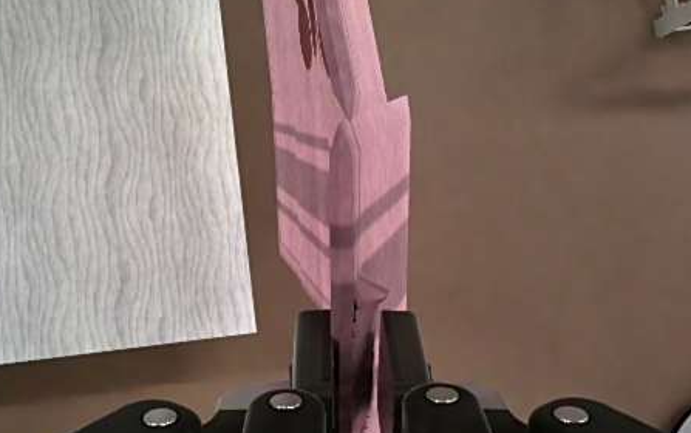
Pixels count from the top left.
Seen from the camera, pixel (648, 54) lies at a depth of six hundred thirty millimetres.
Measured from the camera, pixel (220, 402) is one hundred forty-one millimetres away.
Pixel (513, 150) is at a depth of five hundred ninety-six millimetres.
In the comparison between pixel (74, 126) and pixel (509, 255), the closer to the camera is pixel (74, 126).
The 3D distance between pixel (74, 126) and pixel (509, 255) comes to two hundred ninety-two millimetres.
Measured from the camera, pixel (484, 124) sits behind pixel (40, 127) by one hundred forty-one millimetres.
